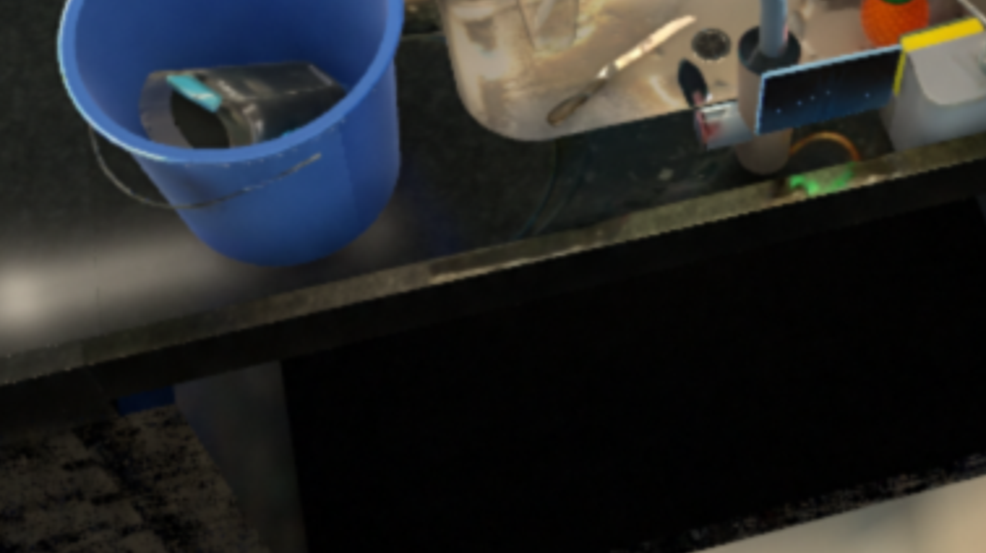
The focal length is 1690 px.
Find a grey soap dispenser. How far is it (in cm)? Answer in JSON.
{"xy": [953, 82], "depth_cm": 153.5}
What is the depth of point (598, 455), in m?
2.313
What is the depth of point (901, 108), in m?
1.611
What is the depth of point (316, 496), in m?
2.270
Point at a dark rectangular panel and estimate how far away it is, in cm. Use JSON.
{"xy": [783, 89], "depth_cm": 138.0}
